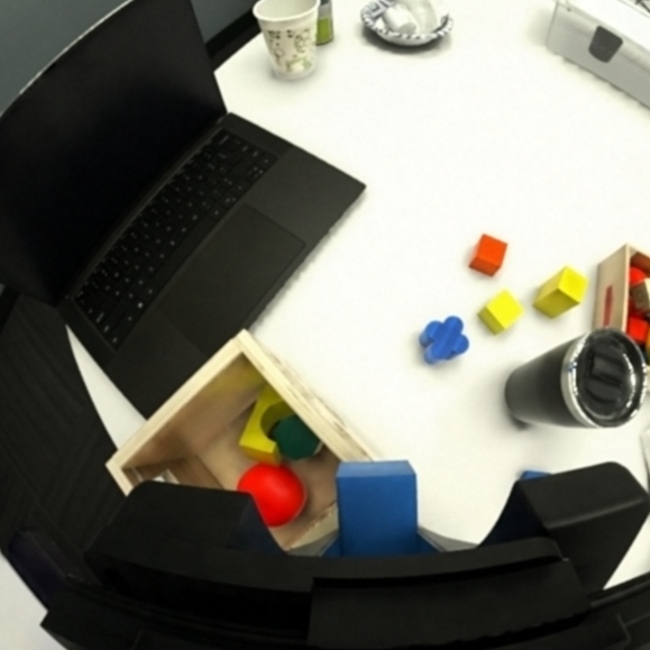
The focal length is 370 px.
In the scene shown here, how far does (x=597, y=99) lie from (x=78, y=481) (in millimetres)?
1719

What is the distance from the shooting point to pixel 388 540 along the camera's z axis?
0.12 metres

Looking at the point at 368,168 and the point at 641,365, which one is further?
the point at 368,168

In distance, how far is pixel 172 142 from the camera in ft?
1.31

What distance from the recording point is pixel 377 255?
1.262 feet

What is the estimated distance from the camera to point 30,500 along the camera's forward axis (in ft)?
3.39

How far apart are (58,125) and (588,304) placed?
1.906 feet

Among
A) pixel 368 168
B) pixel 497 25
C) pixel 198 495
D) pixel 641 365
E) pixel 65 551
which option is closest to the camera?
pixel 198 495

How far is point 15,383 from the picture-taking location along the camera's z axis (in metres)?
1.15

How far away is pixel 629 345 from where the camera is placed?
0.20 m

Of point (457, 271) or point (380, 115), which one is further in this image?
point (380, 115)

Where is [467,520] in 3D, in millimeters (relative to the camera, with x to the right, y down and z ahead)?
(134, 193, 314)

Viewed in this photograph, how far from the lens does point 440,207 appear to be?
39.2cm

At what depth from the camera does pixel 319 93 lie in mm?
450

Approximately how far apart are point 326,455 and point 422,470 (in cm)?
9.3

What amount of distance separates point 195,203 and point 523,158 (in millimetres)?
412

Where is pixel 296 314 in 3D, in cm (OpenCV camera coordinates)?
(-2.8, -1.0, 37.7)

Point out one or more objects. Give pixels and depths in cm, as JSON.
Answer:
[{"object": "black tumbler", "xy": [539, 391], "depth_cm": 24.8}, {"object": "clear plastic bin", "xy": [593, 37], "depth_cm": 36.6}, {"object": "laptop", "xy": [142, 216], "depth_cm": 40.7}]
